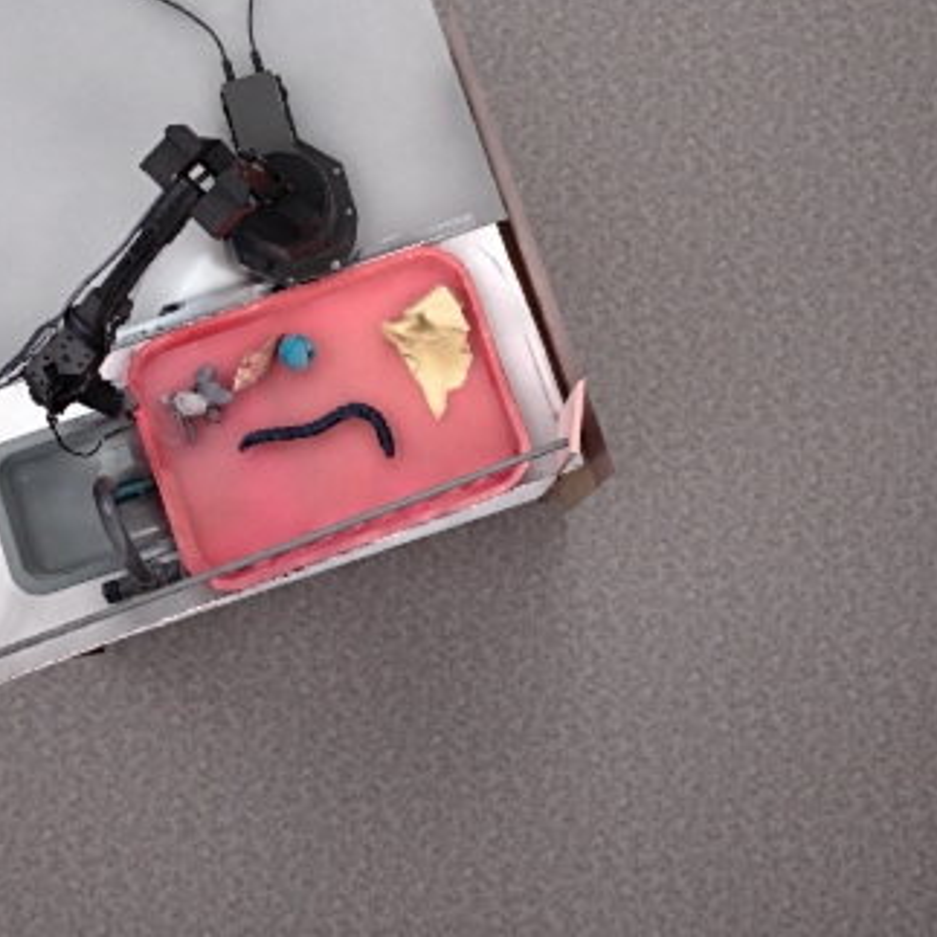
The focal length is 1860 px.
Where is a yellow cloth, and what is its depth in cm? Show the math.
Pixel: (445, 326)
Endpoints: (414, 304), (463, 382)
Size in pixels = √((463 − 414)² + (382 − 304)²) = 92 px
True size ≈ 10.8 cm
Depth = focal length × true size / size in pixels = 1860 × 10.8 / 92 = 218.3 cm
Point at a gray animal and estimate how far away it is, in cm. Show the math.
Pixel: (192, 401)
Endpoints: (176, 419), (223, 386)
Size in pixels = √((223 − 176)² + (419 − 386)²) = 57 px
True size ≈ 6.3 cm
Depth = focal length × true size / size in pixels = 1860 × 6.3 / 57 = 205.6 cm
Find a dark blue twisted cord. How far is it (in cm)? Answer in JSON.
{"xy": [337, 419], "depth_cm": 209.5}
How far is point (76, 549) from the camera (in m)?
2.160
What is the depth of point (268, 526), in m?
2.095
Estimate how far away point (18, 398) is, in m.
2.122
